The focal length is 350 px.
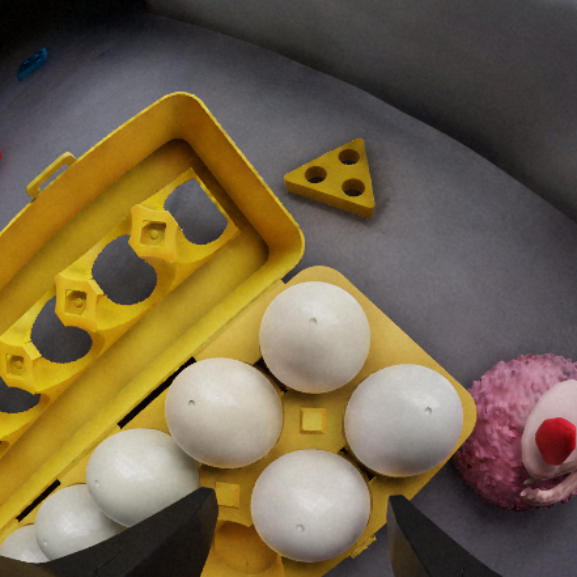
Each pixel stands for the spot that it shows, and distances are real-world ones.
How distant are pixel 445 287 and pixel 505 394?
65 mm

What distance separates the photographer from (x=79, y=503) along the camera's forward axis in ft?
0.338

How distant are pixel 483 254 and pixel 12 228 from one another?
0.740 ft

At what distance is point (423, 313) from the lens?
0.518 feet

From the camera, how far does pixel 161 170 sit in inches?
6.37

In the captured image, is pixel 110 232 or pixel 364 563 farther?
pixel 110 232

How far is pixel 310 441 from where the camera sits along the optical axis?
118 millimetres

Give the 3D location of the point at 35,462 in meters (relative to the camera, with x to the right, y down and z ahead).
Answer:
(-0.143, 0.098, 0.148)

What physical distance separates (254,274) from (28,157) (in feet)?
0.841

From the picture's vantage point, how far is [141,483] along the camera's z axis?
0.097 metres

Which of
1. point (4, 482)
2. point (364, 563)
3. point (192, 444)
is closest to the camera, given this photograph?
point (192, 444)

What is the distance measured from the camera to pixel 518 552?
0.354 ft

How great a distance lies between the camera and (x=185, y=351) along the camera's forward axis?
0.143 meters

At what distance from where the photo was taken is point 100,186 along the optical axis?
150mm

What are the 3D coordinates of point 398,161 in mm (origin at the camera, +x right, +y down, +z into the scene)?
(64, -75, 192)

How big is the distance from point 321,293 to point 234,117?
0.169m
